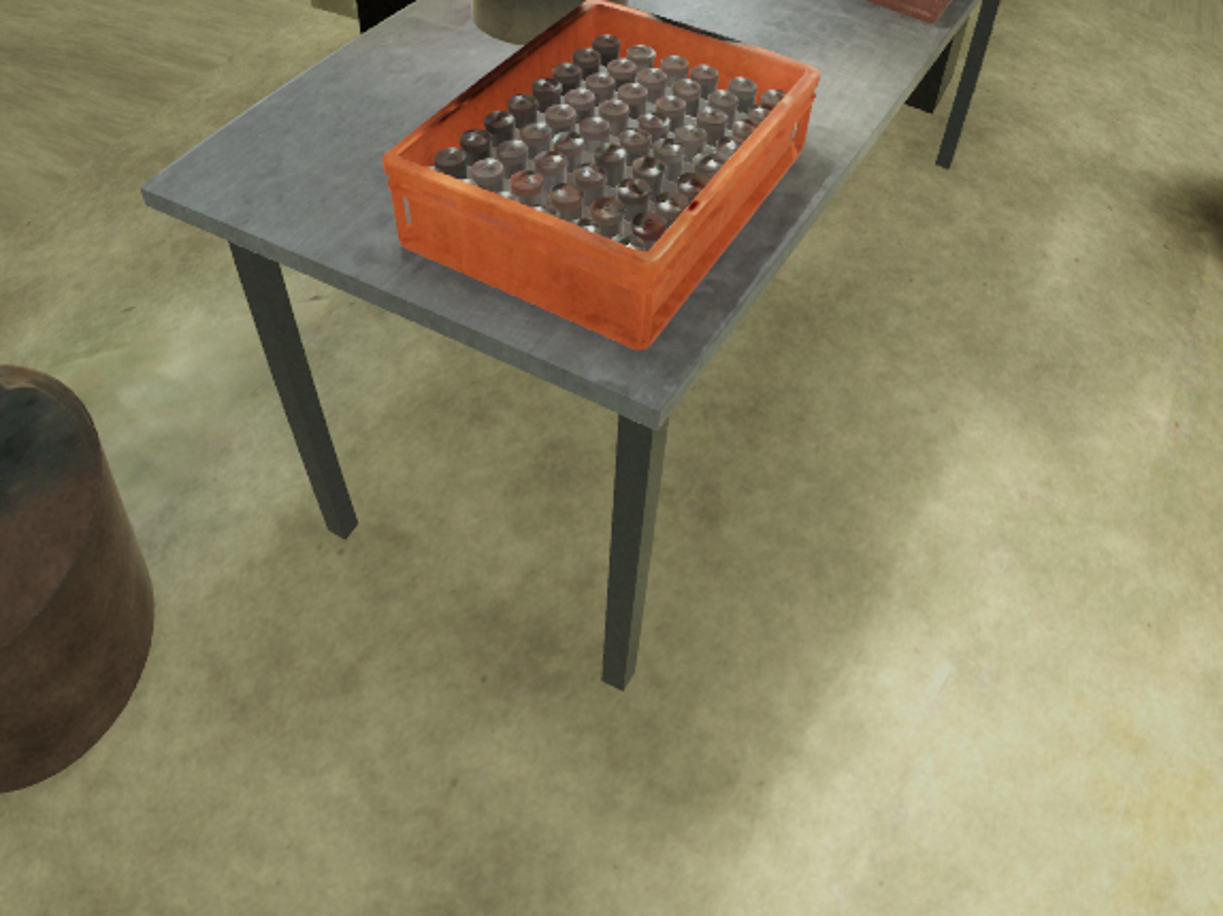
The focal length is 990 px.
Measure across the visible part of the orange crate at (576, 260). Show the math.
Real size ≈ 33.4 cm
Edges: (462, 92), (748, 219)
Apparent size = √((748 - 462)² + (219 - 92)²) = 313 px
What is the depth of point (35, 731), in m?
1.332
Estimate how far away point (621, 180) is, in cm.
99.3
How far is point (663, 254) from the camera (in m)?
0.841
